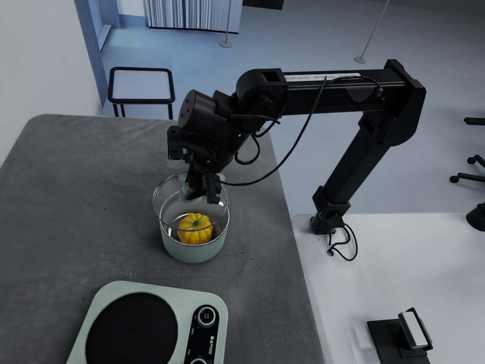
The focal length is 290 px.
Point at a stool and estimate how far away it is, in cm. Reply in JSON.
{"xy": [145, 83], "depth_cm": 163.2}
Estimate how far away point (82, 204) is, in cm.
73.3
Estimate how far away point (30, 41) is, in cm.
91.4
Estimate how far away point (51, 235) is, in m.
0.67
